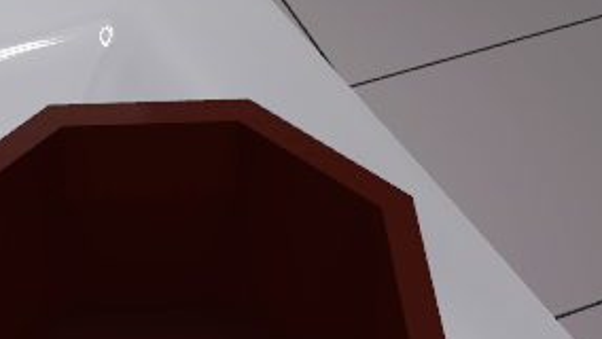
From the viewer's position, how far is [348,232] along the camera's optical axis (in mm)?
67

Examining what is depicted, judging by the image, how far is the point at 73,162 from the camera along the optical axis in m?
0.07

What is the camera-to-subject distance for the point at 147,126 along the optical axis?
0.07 metres

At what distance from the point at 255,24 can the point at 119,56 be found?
20mm

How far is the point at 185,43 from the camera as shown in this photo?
21.1 centimetres

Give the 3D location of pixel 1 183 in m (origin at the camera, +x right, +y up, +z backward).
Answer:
(-0.013, -0.001, -0.065)

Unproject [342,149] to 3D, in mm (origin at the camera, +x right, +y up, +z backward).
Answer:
(5, 3, -199)

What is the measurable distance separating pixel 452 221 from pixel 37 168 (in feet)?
0.42

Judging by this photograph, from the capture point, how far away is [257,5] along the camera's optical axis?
219 mm

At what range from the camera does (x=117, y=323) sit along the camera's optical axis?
76 millimetres

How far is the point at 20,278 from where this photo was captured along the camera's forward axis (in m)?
0.07

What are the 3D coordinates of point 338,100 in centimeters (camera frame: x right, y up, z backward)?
(0.5, 0.9, -20.6)

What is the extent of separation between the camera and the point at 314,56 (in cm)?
21.3

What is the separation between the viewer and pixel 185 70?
8.16 inches

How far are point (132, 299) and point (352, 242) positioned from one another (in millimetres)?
14
